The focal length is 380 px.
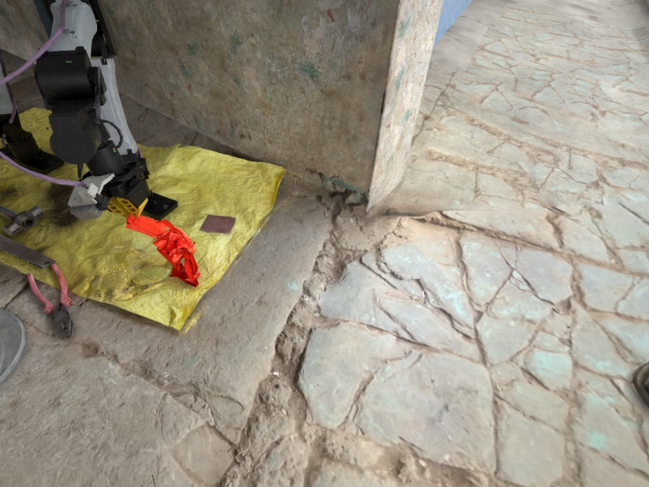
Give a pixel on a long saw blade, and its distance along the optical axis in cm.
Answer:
[22, 248], 86.6 cm

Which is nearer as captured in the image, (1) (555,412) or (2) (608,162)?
(1) (555,412)

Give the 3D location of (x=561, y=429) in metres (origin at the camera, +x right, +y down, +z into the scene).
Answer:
(0.434, 0.342, 0.705)

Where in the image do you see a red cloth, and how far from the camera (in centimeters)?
(190, 276), 76.1 centimeters

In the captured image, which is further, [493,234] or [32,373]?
[493,234]

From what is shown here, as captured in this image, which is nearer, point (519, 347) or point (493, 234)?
point (519, 347)

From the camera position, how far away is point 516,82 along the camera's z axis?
188.2cm

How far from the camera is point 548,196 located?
3.945 ft

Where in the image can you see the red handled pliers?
(62,316)

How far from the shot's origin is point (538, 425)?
705mm

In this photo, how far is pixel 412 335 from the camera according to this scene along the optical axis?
2.624ft

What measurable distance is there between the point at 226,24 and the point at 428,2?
18.54 inches

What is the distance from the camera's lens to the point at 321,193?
3.421ft

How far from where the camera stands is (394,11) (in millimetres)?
693

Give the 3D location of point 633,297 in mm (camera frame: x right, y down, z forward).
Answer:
(769, 134, 958)

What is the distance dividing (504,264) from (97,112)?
92.6 cm

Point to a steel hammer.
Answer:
(25,219)

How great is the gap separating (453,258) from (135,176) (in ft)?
2.41

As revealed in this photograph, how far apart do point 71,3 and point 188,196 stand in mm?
468

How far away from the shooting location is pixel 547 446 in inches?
26.74

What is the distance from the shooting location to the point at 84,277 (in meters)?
0.82
